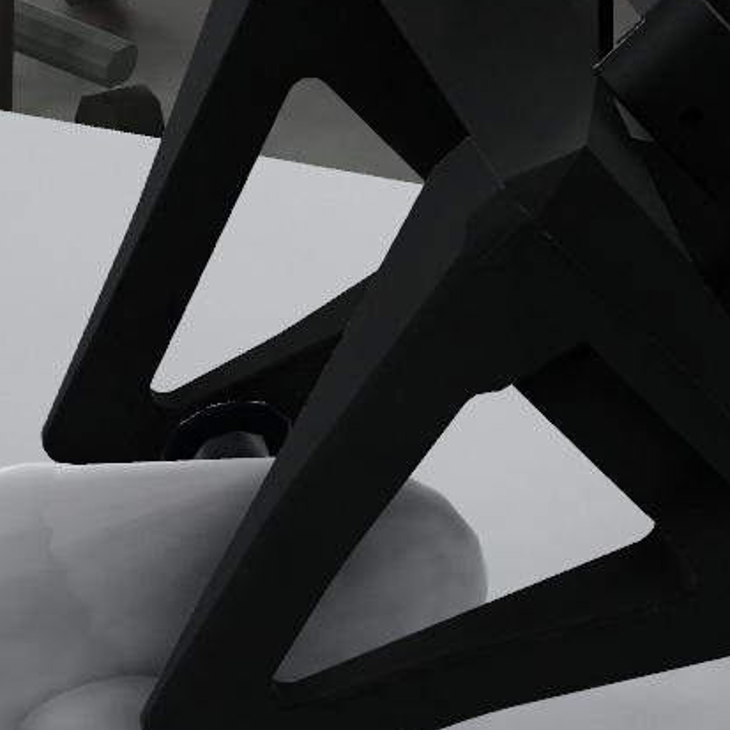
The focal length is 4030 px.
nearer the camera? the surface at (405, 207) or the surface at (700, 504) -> surface at (700, 504)
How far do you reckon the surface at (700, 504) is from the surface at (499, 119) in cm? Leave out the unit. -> 4.8
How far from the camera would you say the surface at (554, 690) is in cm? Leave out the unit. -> 45.1
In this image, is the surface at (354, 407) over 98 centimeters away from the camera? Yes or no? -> No
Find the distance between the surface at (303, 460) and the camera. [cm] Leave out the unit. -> 43.6
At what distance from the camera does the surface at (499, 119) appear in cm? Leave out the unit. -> 43.0
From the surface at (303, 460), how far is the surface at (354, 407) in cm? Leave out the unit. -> 1.1
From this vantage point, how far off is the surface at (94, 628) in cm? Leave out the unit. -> 46.8
